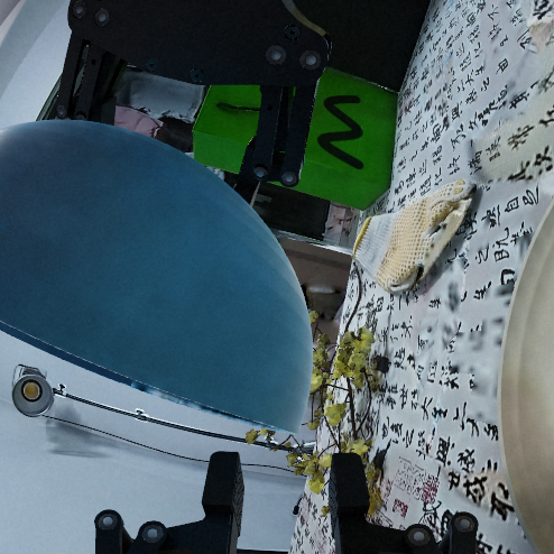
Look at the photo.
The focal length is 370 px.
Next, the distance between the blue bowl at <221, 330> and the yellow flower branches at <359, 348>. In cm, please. 30.2
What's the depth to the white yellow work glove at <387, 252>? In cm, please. 40.0
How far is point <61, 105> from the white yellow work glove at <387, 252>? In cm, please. 35.2
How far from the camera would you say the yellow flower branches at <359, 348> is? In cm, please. 34.7
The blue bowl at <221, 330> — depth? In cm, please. 6.4
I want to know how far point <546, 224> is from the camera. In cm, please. 15.4
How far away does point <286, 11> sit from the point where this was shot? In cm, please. 8.7
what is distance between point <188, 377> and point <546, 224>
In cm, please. 18.4
